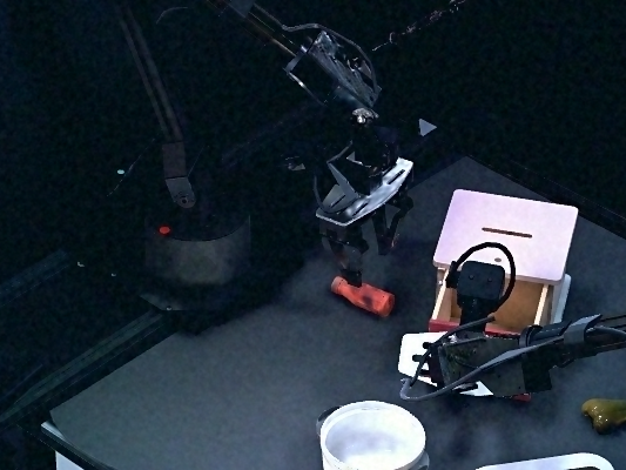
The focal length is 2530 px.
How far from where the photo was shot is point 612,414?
2.838 metres

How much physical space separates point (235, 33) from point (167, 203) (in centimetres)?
26.9

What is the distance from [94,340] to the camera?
2953 millimetres

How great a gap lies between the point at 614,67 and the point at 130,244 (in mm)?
623

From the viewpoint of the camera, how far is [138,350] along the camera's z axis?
2.940 meters

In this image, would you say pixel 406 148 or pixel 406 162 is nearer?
pixel 406 162

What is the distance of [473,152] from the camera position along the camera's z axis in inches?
127.83

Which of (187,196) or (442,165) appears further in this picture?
(442,165)

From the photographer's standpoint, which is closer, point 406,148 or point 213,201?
point 213,201

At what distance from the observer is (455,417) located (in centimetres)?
285.6

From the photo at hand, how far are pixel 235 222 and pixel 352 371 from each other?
0.227 meters

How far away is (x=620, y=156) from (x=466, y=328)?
51.1cm

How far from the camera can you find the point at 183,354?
293.4 centimetres

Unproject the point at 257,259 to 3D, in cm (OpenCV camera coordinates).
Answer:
(-6.6, 2.9, 303.7)

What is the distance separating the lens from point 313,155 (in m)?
2.924

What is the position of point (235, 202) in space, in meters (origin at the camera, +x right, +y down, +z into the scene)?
(-0.092, -0.038, 3.003)

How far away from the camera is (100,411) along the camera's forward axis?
2.851m
